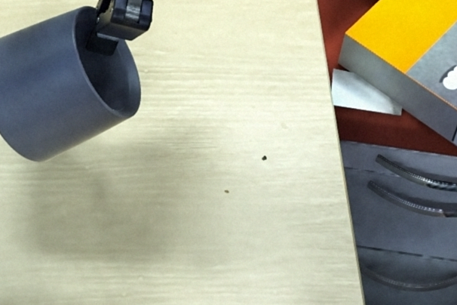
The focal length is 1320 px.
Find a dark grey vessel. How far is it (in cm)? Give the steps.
Pixel: (41, 66)
Endpoints: (31, 25), (88, 140)
Span in pixels = √((88 − 31)² + (140 − 25)²) = 128 px
Physical span ≈ 9.1 cm
Depth = focal length × physical span ÷ span in pixels = 1320 × 9.1 ÷ 128 = 93.8 cm
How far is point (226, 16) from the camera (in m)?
1.12
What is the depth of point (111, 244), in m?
0.98
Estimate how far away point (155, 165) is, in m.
1.02
